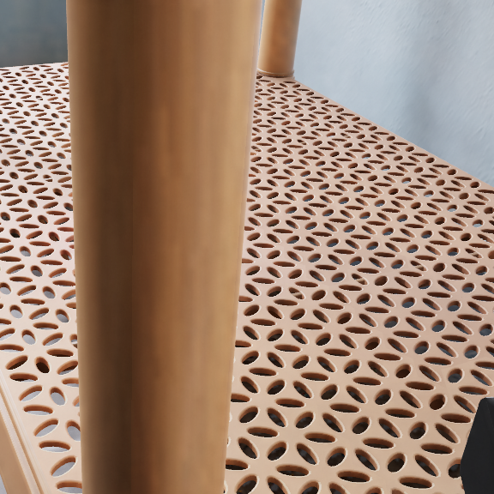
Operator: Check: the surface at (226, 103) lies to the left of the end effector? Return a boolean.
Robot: False
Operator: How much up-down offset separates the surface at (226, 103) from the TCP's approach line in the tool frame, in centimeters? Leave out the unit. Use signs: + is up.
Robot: 2.6
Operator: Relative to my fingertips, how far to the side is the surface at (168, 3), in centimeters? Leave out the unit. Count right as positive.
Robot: 0.5
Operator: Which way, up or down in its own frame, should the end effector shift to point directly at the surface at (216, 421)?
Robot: down
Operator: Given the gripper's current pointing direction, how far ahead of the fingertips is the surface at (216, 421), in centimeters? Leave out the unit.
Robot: 6.4
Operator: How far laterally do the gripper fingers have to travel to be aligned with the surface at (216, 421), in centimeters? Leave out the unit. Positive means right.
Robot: 1.7
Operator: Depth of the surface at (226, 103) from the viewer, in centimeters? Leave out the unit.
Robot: 14.9
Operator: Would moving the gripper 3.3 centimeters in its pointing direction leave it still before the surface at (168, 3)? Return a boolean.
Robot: True
